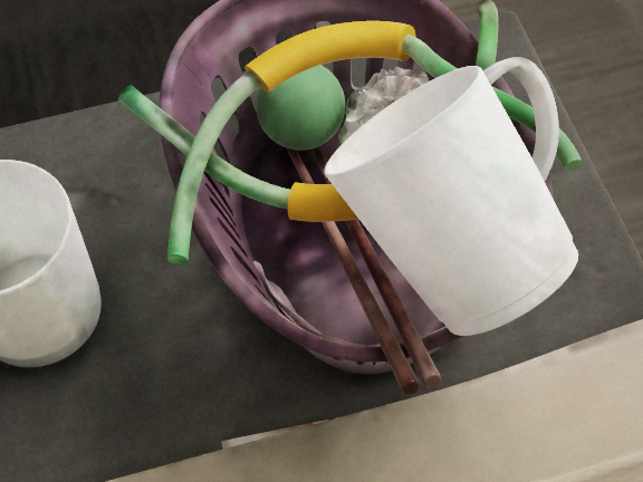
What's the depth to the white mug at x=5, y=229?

About 517 millimetres from the camera.

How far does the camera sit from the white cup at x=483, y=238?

It's about 375 millimetres away.

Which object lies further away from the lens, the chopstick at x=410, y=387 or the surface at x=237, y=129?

The surface at x=237, y=129 is the more distant one.

